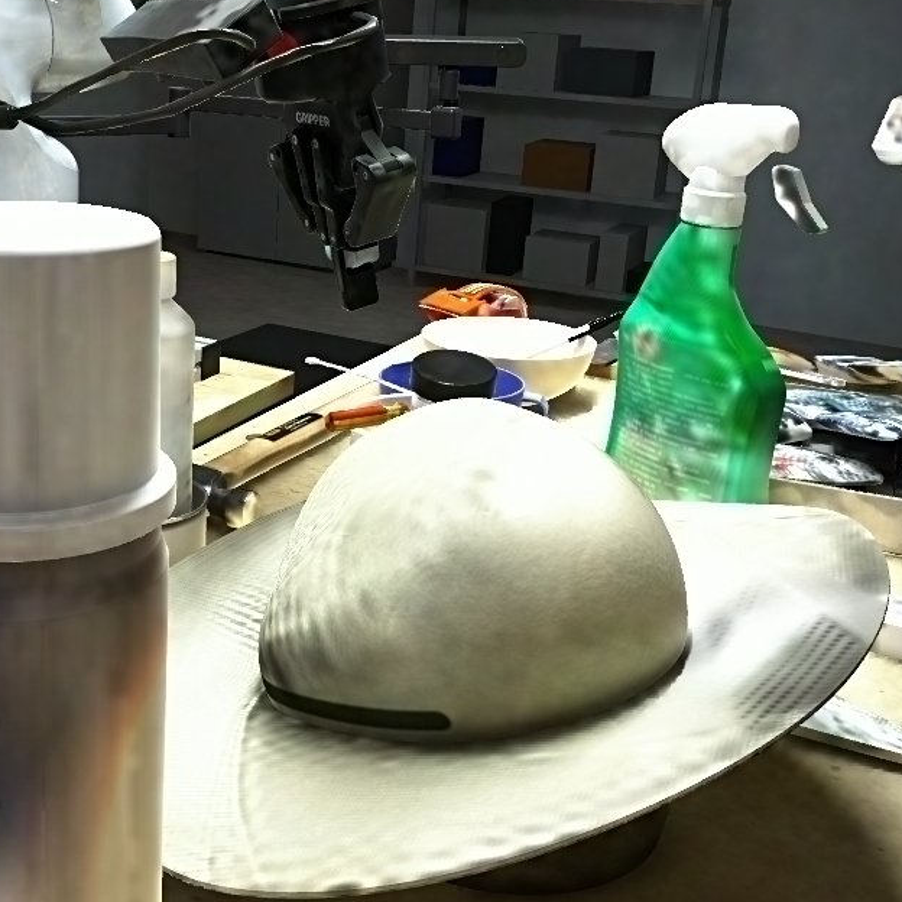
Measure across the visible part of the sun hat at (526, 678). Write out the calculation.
Actual size ~ 17.4 cm
Opposite edges: (526, 410), (526, 894)
Apparent size = 894 - 410 = 484 px
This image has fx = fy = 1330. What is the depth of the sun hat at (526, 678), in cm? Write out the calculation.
Distance = focal length * actual size / apparent size = 1330 * 17.4 / 484 = 47.8 cm
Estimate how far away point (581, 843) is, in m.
0.475
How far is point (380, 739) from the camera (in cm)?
49.2
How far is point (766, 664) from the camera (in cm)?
45.6
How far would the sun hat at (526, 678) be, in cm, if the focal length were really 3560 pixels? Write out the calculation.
Distance = focal length * actual size / apparent size = 3560 * 17.4 / 484 = 128.0 cm
